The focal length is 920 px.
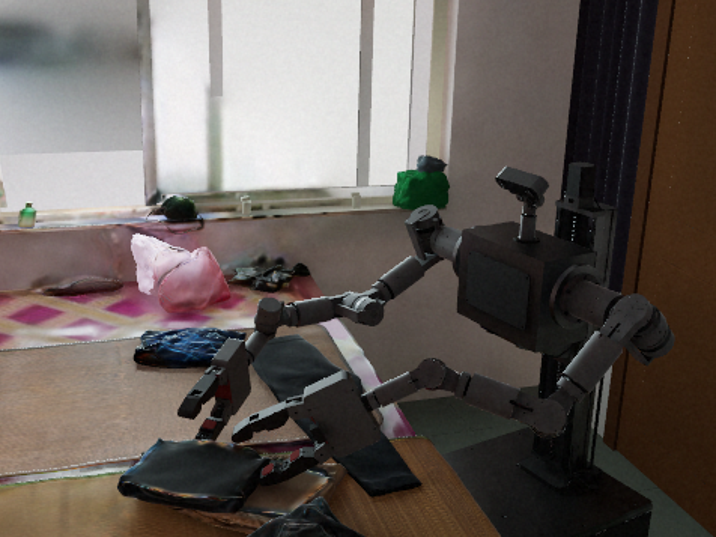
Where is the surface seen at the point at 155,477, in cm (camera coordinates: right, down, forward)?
(-45.6, 47.1, 207.9)

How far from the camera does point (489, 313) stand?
242.6 centimetres

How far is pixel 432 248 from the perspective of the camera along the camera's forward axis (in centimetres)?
269.4

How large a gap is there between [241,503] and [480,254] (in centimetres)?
89.6

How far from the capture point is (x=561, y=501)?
8.524ft

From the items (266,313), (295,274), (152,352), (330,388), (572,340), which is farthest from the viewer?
(295,274)

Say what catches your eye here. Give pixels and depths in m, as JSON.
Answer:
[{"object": "blue patterned garment", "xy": [184, 340], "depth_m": 2.889}, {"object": "dark folded garment", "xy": [169, 471], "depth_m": 2.117}, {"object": "green bag", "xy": [408, 194], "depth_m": 3.695}, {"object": "brownish-grey cloth", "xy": [89, 288], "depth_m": 3.370}, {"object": "dark green pouch", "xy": [179, 205], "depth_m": 3.461}]

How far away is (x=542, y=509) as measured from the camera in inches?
100.79

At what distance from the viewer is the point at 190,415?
2.195 metres

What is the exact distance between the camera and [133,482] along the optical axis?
6.702ft

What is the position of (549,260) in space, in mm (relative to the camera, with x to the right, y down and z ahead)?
(466, -18, 2237)

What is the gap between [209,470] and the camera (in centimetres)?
213.4

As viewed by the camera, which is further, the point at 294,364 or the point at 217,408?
the point at 294,364

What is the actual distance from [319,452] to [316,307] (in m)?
0.632

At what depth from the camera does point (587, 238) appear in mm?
2442

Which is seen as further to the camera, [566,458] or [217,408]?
[566,458]

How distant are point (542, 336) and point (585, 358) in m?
0.267

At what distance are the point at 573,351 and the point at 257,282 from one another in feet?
4.442
